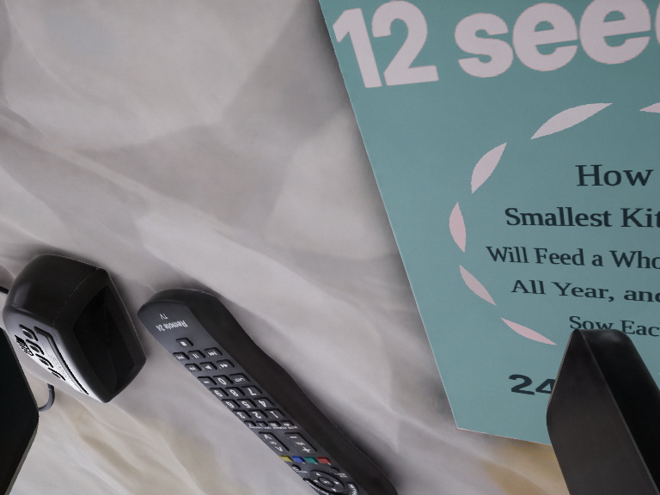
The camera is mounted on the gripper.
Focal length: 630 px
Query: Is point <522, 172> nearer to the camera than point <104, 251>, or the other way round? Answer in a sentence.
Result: It looks like point <522, 172> is nearer.
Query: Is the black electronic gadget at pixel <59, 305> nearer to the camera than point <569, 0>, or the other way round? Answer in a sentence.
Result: It looks like point <569, 0> is nearer.
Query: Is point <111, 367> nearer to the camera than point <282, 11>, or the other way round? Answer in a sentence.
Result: It looks like point <282, 11> is nearer.
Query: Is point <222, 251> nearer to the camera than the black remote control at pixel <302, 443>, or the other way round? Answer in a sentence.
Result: It looks like point <222, 251> is nearer.
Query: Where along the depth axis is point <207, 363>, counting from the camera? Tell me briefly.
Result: Estimated at 0.338 m.
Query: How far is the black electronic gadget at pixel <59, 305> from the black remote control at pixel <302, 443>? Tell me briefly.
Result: About 0.155 m apart.
